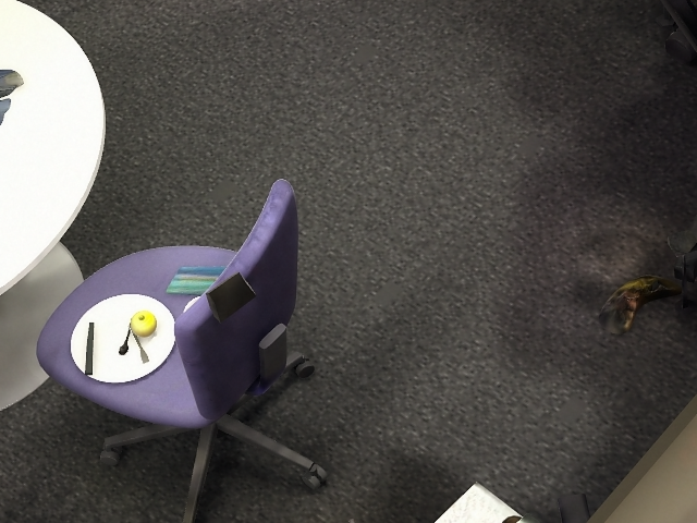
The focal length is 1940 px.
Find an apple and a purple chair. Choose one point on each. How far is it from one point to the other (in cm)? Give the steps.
Apple: at (145, 318), depth ≈ 467.6 cm
Purple chair: at (235, 356), depth ≈ 440.1 cm
Gap across the image ≈ 24.7 cm
Depth gap = 467.6 − 440.1 = 27.5 cm
Distance = √(gap across the image² + depth gap²) = √(24.7² + 27.5²) = 37.0 cm
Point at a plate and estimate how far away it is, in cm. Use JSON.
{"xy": [126, 368], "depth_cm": 466.7}
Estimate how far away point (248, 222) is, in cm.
559.7
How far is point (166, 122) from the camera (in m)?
5.882
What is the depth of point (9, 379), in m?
5.380
